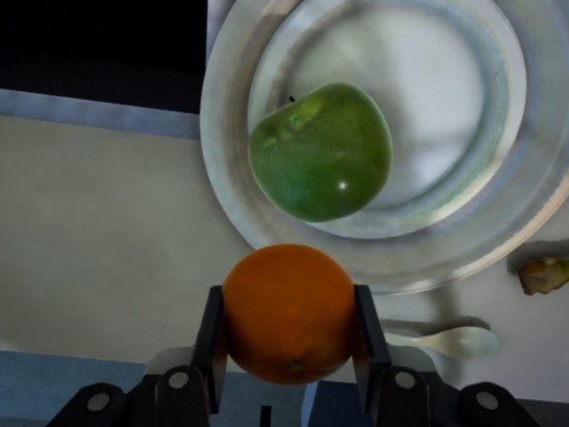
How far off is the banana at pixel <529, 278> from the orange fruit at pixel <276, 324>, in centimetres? 22.8cm
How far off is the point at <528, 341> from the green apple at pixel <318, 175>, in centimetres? 26.3cm
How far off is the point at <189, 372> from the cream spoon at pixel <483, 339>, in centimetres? 28.2cm
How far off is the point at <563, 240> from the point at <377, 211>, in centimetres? 13.6cm
